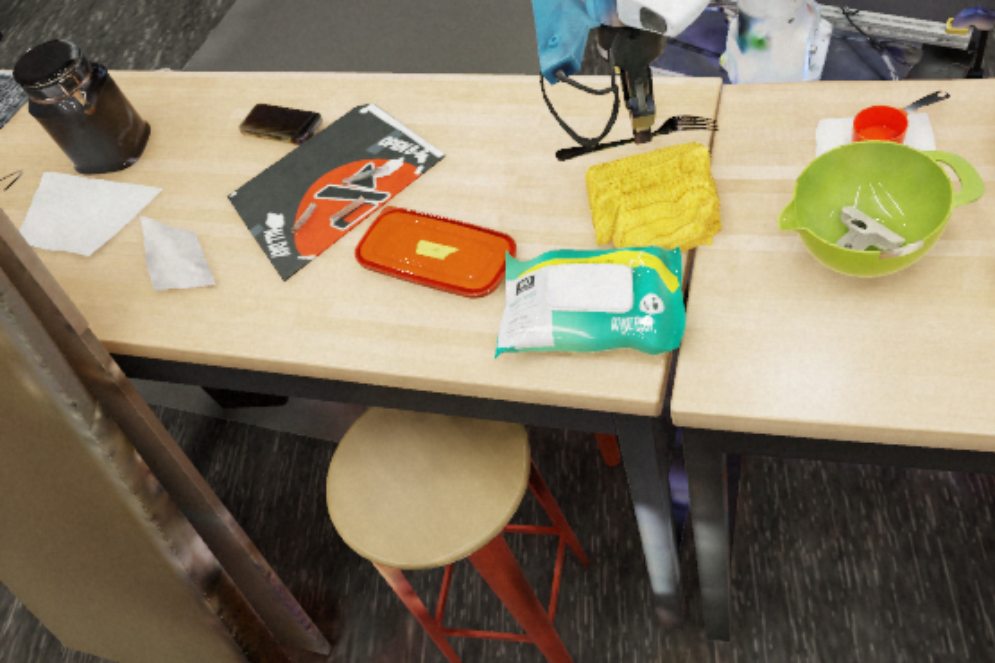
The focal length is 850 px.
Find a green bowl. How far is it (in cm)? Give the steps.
Pixel: (839, 174)
Edge pixels: (817, 260), (923, 150)
Size in pixels = √((923 − 817)² + (260 − 150)²) = 153 px
Real size ≈ 19.5 cm
Depth = focal length × real size / size in pixels = 850 × 19.5 / 153 = 108.3 cm
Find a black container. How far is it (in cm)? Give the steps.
Pixel: (51, 76)
Edge pixels: (48, 132), (114, 81)
Size in pixels = √((114 − 48)² + (132 − 81)²) = 83 px
Real size ≈ 13.3 cm
Depth = focal length × real size / size in pixels = 850 × 13.3 / 83 = 136.2 cm
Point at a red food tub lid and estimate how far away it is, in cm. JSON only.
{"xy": [481, 255], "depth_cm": 118.8}
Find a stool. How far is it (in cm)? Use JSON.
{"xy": [483, 472], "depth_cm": 134.1}
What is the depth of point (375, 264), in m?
1.216
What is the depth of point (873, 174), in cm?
110.7
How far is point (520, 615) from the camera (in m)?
1.551
